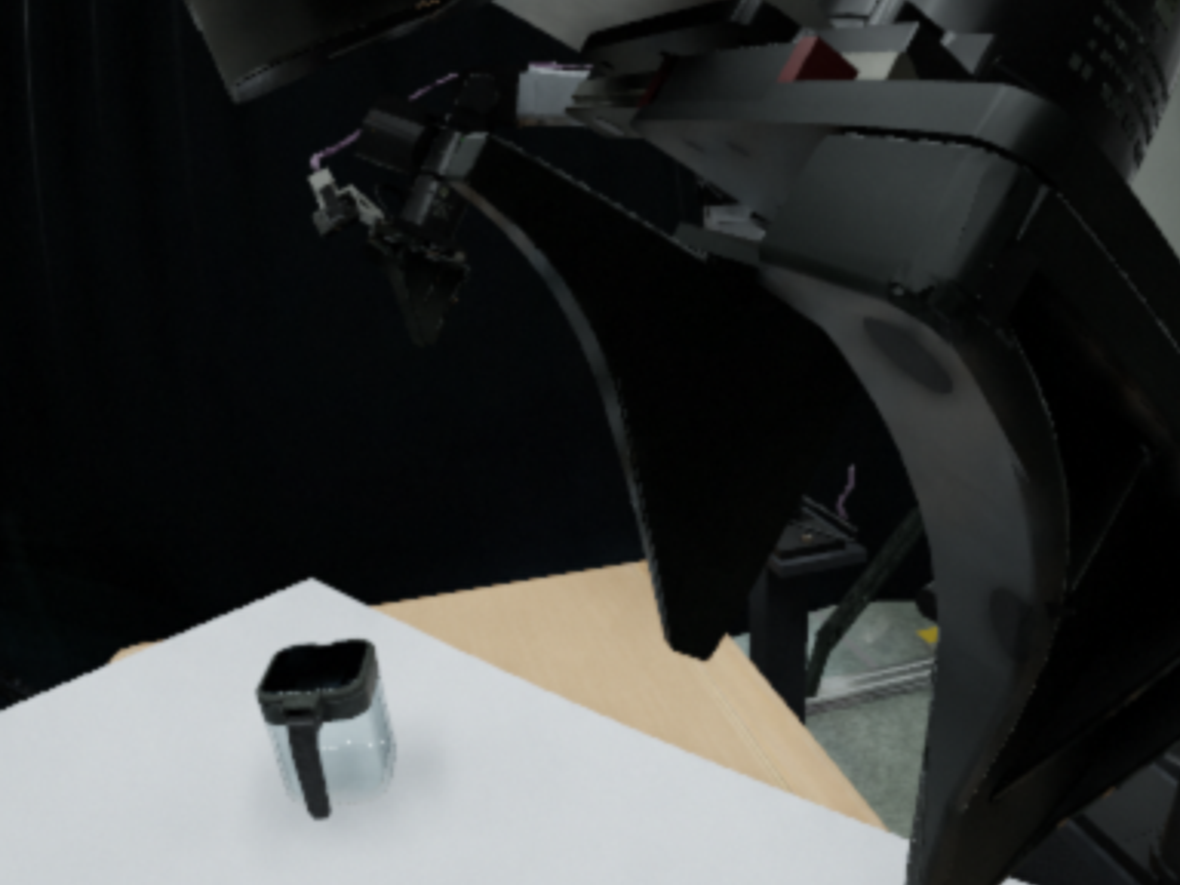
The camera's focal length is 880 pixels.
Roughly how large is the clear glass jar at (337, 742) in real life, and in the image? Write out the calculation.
Physical size ≈ 11.4 cm
Opposite edges: (305, 642), (356, 801)
Size in the image = √((356 − 305)² + (801 − 642)²) = 167 px
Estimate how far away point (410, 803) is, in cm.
55.6
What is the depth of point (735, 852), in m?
0.485
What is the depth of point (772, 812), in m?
0.514
